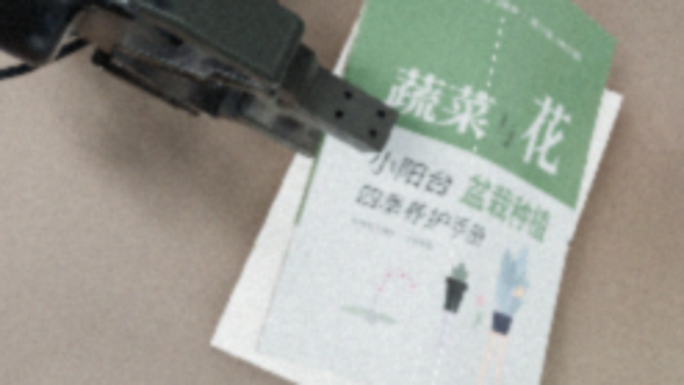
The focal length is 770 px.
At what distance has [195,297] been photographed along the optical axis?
0.49m

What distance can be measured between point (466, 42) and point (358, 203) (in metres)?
0.10

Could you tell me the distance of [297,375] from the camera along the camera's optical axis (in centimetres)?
44.4

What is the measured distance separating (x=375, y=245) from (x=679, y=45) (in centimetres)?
27.8

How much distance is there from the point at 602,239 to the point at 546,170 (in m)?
0.09

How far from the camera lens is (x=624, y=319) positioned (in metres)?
0.48

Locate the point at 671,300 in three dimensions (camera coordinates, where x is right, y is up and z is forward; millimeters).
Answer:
(205, -67, 481)

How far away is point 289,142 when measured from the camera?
1.256ft

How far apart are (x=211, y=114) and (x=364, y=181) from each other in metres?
0.08

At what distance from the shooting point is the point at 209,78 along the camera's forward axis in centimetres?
30.5

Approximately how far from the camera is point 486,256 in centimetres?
40.2

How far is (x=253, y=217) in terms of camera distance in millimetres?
496

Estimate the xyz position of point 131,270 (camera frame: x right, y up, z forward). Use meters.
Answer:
(-0.134, -0.049, 0.491)

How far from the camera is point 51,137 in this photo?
0.51m

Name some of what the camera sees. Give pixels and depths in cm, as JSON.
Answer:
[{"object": "green book", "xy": [450, 20], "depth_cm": 40.3}]
